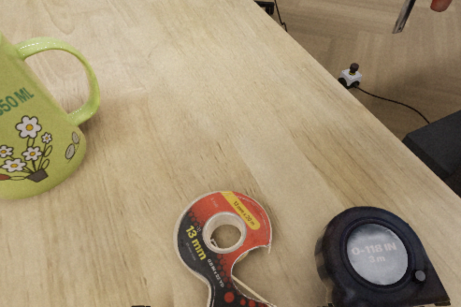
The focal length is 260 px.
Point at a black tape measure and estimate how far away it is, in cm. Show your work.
Location: (370, 262)
Endpoints: (321, 281), (424, 249)
Span in the image = √((424 - 321)² + (281 - 249)²) = 108 px
Physical span ≈ 6.1 cm
Depth = focal length · physical span / span in the image = 260 · 6.1 / 108 = 14.7 cm
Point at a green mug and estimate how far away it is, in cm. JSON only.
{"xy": [5, 130], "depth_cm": 15.9}
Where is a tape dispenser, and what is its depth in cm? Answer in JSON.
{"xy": [250, 219], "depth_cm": 17.7}
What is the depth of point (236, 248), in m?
0.166
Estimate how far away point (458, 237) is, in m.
0.186
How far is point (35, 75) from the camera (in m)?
0.179
